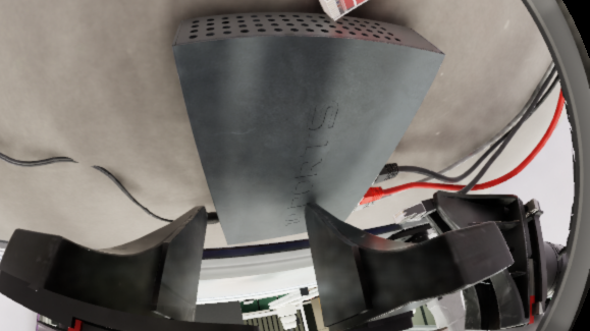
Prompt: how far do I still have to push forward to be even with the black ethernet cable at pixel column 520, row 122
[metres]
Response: 0.04 m

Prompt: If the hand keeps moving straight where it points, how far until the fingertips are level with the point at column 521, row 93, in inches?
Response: 2 in

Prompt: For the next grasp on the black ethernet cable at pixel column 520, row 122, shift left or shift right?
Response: right

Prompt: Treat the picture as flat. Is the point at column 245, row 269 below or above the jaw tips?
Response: below

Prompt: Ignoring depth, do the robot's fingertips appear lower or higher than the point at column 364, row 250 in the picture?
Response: higher

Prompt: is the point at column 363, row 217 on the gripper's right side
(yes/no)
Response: yes

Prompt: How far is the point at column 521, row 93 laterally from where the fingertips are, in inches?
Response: 10 in right

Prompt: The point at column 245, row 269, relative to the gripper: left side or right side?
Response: left

